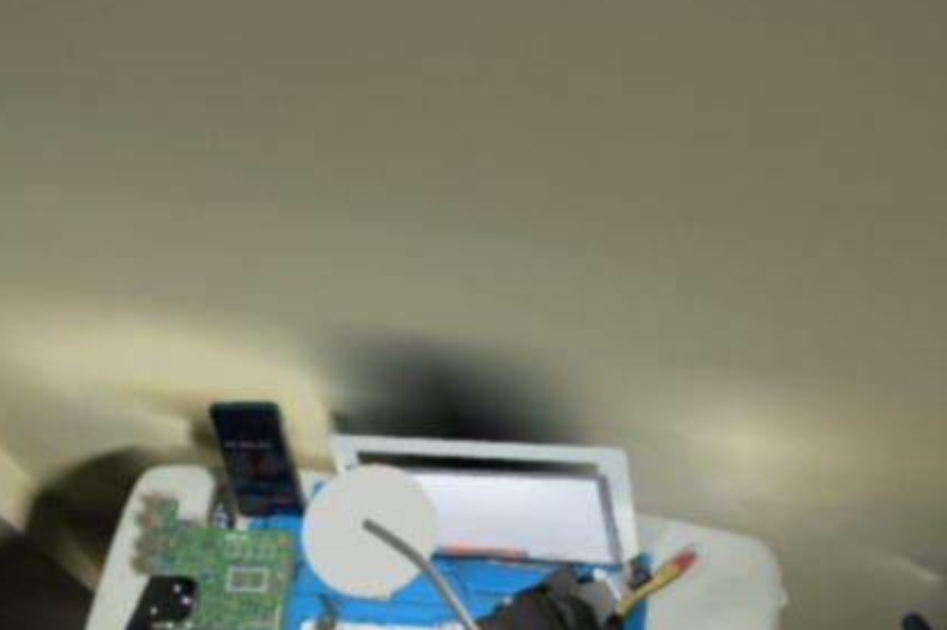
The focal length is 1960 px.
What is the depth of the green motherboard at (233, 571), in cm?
221.8
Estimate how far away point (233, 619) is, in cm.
212.6
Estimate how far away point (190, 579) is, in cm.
217.5
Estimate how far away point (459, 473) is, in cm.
199.4
